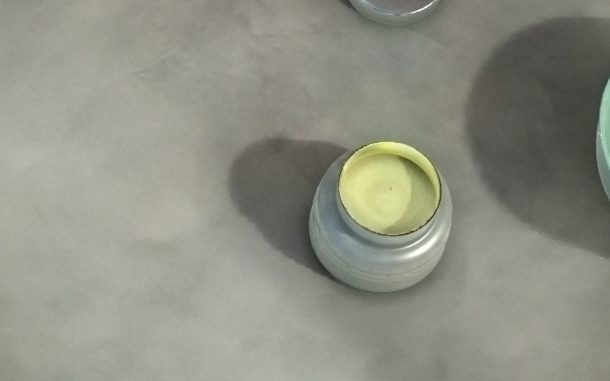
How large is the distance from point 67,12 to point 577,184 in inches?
12.76

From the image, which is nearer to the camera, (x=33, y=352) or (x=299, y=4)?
(x=33, y=352)

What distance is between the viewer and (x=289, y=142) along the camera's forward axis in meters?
1.332

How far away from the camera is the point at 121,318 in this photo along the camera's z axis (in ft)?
4.184

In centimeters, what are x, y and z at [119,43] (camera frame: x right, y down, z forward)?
(-11.2, -8.9, 134.9)

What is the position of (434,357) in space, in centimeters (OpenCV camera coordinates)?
(7.4, 9.6, 128.3)

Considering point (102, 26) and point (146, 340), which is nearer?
point (146, 340)

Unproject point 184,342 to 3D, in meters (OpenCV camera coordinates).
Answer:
(-0.069, 0.087, 1.273)

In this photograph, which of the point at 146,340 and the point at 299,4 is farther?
the point at 299,4

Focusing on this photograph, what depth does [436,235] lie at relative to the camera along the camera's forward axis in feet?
4.165

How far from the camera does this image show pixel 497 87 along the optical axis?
136.0cm

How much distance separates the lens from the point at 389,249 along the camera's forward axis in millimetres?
1261

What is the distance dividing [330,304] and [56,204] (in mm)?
169

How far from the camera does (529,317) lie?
129.9 cm

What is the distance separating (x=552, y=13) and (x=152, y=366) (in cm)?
34.0

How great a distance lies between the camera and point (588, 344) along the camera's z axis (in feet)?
4.249

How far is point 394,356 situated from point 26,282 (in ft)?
0.704

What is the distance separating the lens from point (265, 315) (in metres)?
1.284

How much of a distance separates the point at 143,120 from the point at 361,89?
0.133 meters

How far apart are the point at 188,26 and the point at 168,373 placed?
22.3 centimetres

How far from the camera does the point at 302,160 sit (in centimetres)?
132.8
